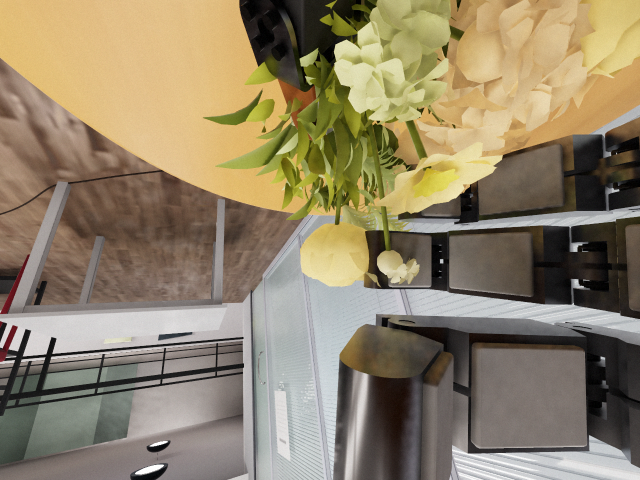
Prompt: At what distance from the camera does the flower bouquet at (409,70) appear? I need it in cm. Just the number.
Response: 6.6

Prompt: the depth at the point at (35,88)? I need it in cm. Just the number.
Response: 98.6

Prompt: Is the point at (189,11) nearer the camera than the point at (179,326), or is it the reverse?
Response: point at (189,11)

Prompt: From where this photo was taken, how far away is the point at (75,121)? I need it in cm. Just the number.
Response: 112.4

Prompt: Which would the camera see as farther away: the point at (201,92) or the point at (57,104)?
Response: point at (57,104)

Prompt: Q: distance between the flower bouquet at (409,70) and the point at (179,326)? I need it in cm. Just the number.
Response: 198.9

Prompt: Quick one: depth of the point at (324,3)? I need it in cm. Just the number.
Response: 7.2

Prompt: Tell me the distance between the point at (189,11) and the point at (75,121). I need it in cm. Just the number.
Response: 129.6

